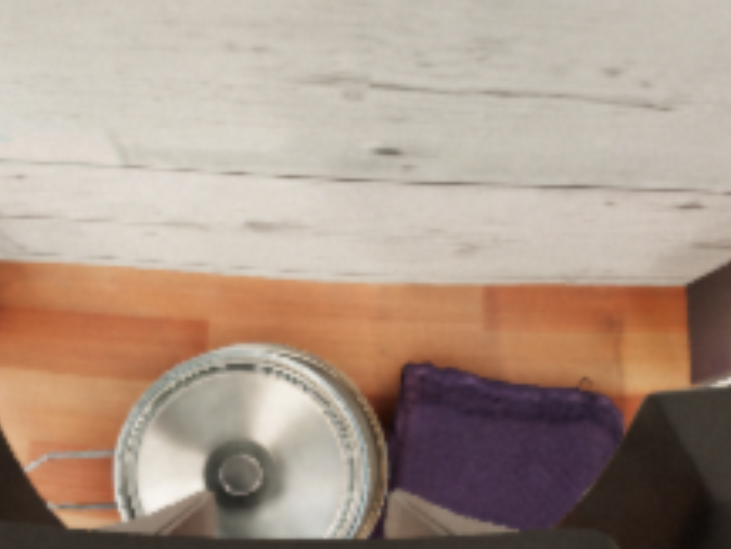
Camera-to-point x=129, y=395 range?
30.1cm
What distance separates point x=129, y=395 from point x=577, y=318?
19.6cm
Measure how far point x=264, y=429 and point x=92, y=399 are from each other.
8.0cm
